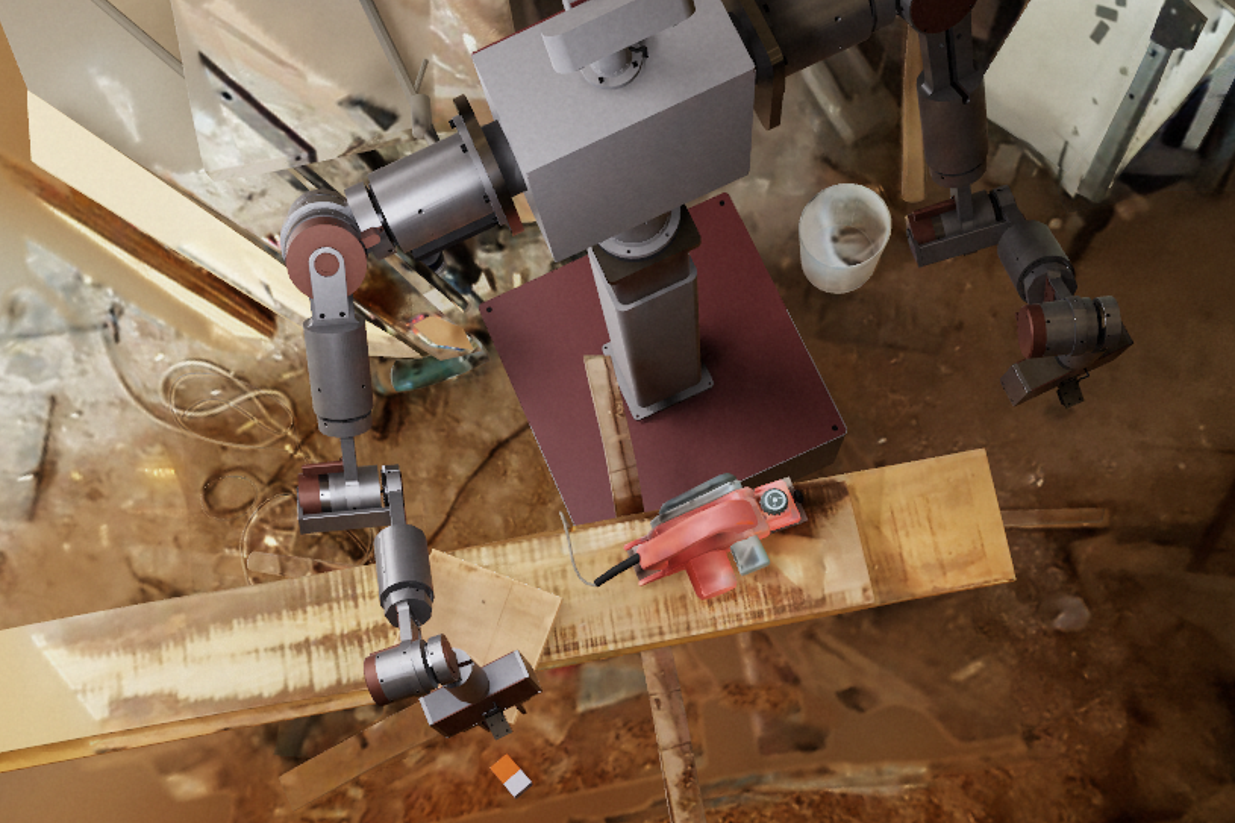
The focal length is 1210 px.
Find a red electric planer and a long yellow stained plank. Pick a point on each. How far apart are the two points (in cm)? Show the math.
Red electric planer: pixel (699, 534), depth ≈ 169.9 cm
Long yellow stained plank: pixel (281, 631), depth ≈ 189.7 cm
Gap in the image plane ≈ 65.6 cm
Depth gap = 189.7 - 169.9 = 19.8 cm
Total distance = √(gap in the image plane² + depth gap²) = √(65.6² + 19.8²) = 68.5 cm
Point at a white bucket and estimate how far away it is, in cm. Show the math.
Location: (840, 229)
Edges: (844, 183), (844, 292)
Apparent size = 292 - 183 = 109 px
Real size ≈ 24.1 cm
Distance = focal length · real size / apparent size = 1210 · 24.1 / 109 = 267.5 cm
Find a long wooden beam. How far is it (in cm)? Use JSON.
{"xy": [684, 820], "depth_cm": 179.7}
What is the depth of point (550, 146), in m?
1.361
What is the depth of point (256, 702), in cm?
188.2
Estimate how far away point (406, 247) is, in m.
1.467
